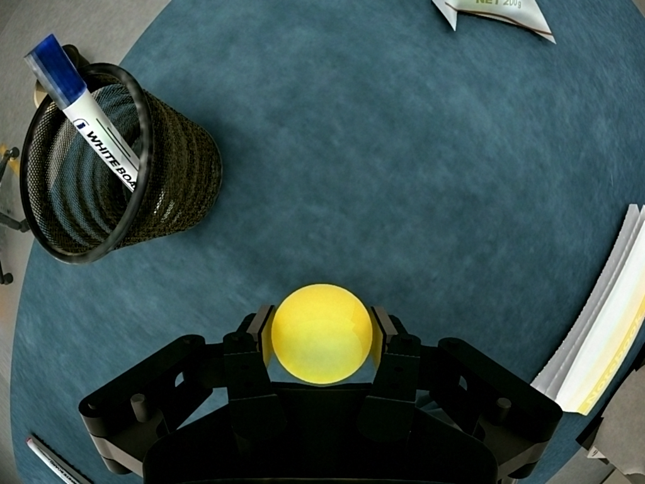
Is the black mesh pen cup near (167, 165) less than 8 cm out from the lens?
No
Is the white nut snack bag near (489, 12) less than 30 cm out from the lens?
Yes
Is the point at (497, 164) less than 30 cm out from the lens?
Yes
Is the point at (333, 188) less than 9 cm out from the lens?
No
Is the point at (91, 67) less than 6.2 cm out from the lens?
No
Is the point at (399, 80) less than 40 cm out from the lens?
Yes
